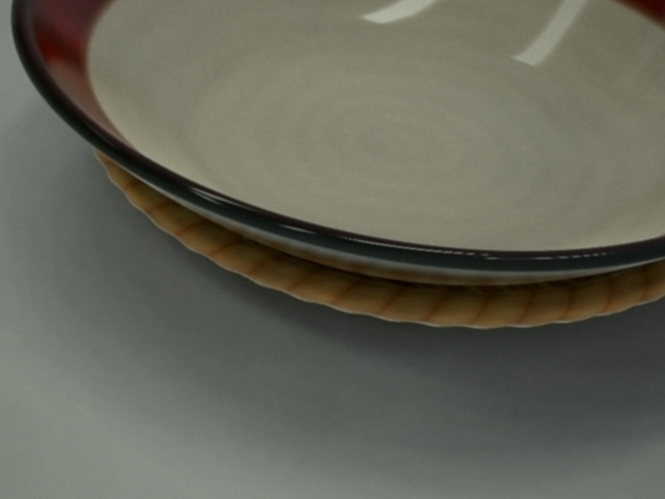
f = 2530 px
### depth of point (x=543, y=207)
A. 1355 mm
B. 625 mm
B.

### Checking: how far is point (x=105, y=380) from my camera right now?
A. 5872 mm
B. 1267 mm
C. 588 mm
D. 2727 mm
C.

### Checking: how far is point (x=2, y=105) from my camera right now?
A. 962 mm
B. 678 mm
B.

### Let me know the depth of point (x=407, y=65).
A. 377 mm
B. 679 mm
B.

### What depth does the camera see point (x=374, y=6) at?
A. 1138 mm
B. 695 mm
B.

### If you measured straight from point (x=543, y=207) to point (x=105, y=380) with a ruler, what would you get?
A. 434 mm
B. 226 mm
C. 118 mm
C.

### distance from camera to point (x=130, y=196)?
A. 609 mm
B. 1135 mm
A.

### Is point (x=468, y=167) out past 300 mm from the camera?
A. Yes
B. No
A.

